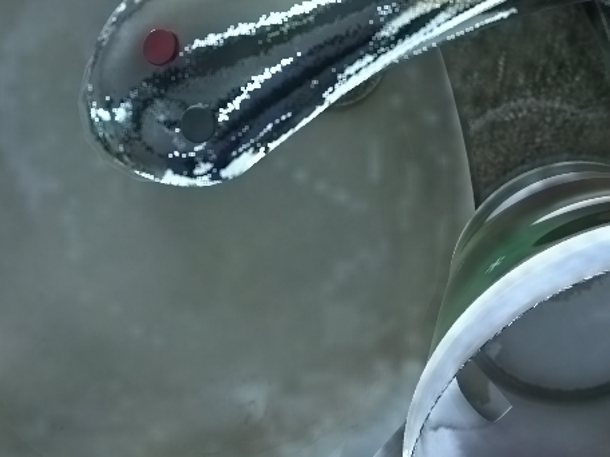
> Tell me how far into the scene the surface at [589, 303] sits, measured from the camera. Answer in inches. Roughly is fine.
about 8 in
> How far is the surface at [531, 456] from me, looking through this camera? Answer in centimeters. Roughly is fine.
about 18 cm
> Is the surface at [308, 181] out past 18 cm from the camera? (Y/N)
Y
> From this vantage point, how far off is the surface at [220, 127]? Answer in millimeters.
about 86 mm
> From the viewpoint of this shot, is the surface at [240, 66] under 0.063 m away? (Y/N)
N
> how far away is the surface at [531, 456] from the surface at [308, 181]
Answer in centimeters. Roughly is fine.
about 21 cm
